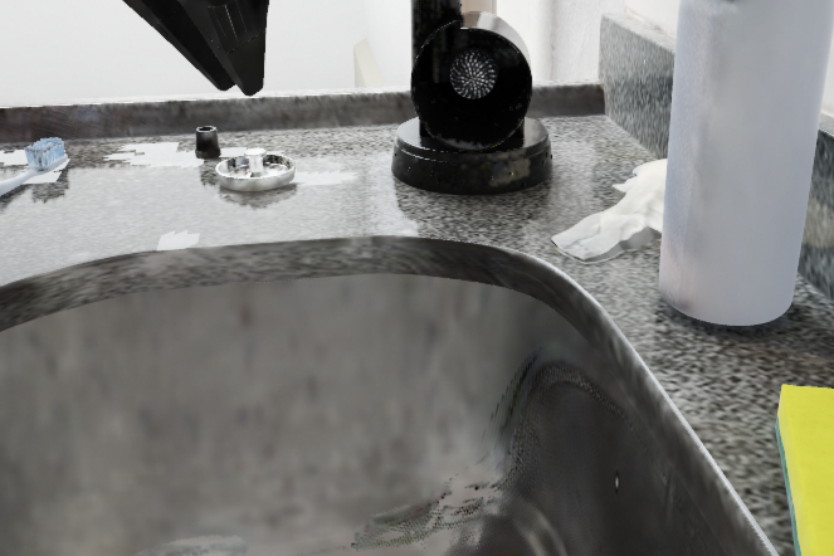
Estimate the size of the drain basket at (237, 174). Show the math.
True span ≈ 4.5 cm
Opposite edges: (215, 169), (295, 169)
Span in the image = 295 - 215 = 80 px
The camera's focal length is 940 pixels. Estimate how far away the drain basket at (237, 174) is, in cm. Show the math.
Distance = focal length · true span / span in the image = 940 · 4.5 / 80 = 52.9 cm
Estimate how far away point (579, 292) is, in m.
0.41
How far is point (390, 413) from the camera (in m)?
0.50
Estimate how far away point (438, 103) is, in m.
0.56
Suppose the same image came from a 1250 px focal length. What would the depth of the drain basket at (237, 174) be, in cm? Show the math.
Distance = focal length · true span / span in the image = 1250 · 4.5 / 80 = 70.3 cm
